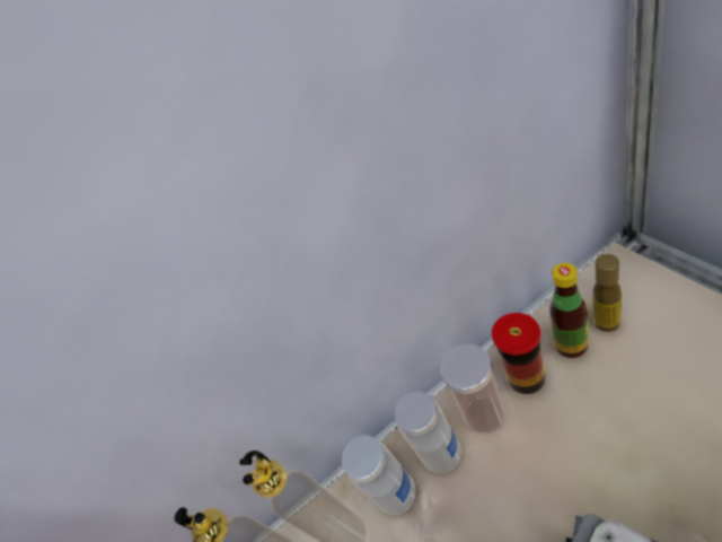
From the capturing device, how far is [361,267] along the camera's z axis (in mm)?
610

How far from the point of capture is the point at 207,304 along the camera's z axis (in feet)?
1.70

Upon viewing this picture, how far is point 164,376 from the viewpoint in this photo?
1.752 feet

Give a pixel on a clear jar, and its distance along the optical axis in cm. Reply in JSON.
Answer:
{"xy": [384, 489], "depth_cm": 62.1}

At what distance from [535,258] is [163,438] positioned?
24.72 inches

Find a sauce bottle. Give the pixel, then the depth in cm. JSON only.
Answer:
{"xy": [573, 308], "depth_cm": 66.6}

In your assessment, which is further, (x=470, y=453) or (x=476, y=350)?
(x=470, y=453)

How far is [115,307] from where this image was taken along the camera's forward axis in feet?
1.53

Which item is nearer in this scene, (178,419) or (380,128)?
(380,128)

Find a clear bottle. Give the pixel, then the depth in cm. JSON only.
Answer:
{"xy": [304, 499], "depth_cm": 55.1}

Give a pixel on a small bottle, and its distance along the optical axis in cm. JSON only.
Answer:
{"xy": [606, 305], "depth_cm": 70.8}

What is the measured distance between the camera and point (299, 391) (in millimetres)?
663

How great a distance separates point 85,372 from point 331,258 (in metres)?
0.29

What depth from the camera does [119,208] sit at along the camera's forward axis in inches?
16.64

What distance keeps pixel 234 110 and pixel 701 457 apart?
2.278 feet

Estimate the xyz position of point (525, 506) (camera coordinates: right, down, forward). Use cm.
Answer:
(22.2, 31.8, 64.3)

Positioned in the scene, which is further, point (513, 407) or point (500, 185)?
point (513, 407)

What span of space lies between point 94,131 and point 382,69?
0.28 meters

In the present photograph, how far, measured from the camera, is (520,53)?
1.890 feet

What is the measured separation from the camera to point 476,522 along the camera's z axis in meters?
0.65

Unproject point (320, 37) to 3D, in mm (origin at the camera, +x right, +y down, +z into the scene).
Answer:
(-37, -217, 443)
